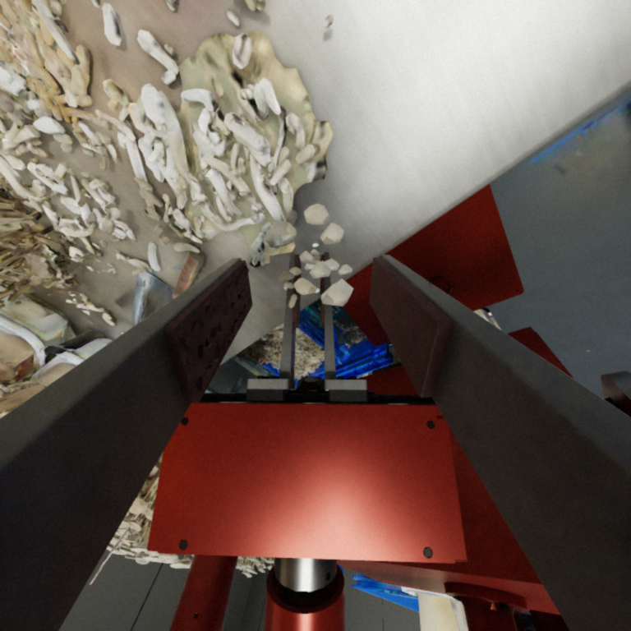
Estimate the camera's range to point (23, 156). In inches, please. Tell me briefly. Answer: Roughly 12.9in from the viewpoint.
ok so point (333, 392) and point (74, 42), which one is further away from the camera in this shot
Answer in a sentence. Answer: Point (74, 42) is deeper.
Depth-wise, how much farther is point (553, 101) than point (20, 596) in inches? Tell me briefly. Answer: Around 7.4in, I think.
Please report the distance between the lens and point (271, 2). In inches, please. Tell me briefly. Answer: Depth: 8.0in.
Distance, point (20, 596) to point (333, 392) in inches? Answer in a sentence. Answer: It comes to 5.0in.
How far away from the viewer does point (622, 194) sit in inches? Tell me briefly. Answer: Depth: 31.5in.
